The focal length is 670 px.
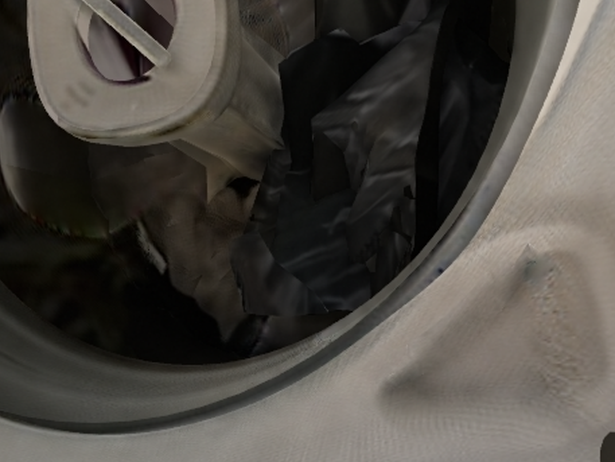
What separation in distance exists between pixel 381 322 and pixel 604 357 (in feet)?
0.28

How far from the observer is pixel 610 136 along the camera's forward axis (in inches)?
8.55

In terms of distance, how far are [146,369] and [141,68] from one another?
20.5cm

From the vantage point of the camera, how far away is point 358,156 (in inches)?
20.28

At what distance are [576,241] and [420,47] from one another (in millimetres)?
308

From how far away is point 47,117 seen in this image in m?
0.68

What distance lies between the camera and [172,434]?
0.868ft

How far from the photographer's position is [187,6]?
0.36 meters

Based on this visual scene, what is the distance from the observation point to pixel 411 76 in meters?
0.49

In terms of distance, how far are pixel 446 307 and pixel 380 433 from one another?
2.00 inches

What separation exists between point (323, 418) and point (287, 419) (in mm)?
16

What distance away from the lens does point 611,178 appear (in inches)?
8.41

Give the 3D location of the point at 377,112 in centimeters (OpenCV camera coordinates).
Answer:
(4.7, -8.1, 49.8)

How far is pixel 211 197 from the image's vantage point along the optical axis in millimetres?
655

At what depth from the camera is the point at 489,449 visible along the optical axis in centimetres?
19.8

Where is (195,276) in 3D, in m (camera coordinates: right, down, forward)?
(-0.116, 0.048, 0.682)

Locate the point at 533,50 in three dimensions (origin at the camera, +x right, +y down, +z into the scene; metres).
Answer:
(0.094, -0.075, 0.309)
